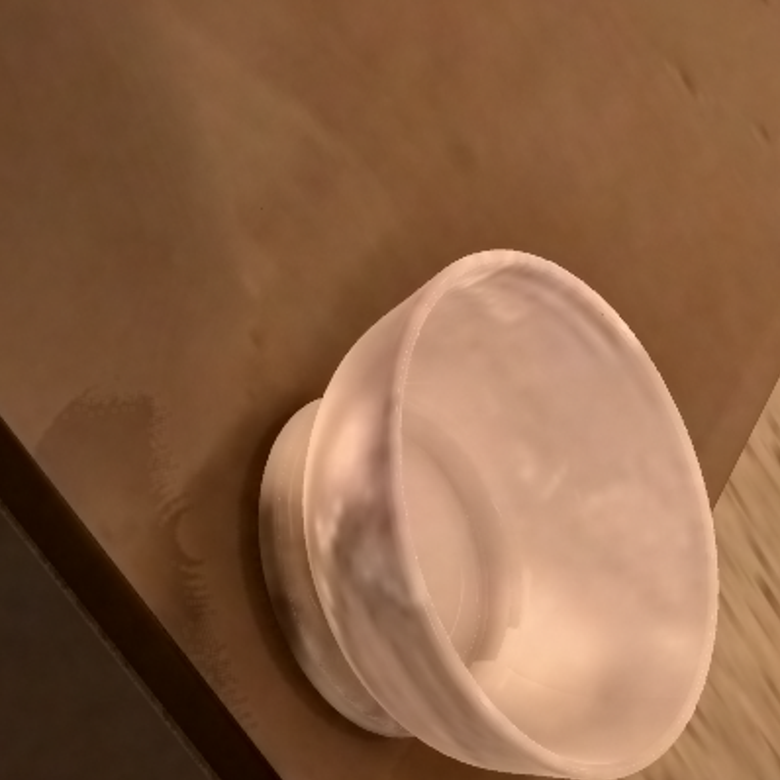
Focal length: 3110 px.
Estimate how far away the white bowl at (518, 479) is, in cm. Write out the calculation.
True span ≈ 12.4 cm
Edges: (487, 251), (487, 768)
Span in pixels = 768 − 251 = 517 px
Depth = focal length × true span / span in pixels = 3110 × 12.4 / 517 = 74.6 cm
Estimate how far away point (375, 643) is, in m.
0.711
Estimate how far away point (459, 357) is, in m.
0.784
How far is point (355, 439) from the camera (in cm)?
70.8
